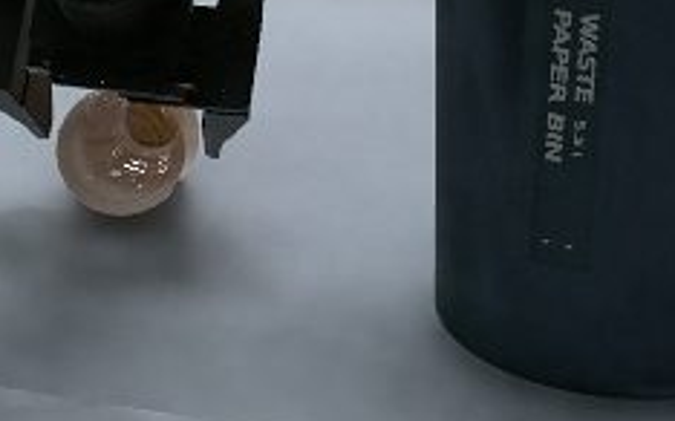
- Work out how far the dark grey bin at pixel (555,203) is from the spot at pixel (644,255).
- 4.2 cm
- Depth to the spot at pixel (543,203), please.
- 80.3 cm
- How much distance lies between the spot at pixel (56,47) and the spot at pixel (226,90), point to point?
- 8.2 cm
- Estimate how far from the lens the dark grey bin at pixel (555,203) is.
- 80.0 cm
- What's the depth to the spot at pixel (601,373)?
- 82.7 cm
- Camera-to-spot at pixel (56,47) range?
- 89.1 cm
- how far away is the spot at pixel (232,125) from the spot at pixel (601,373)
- 21.5 cm
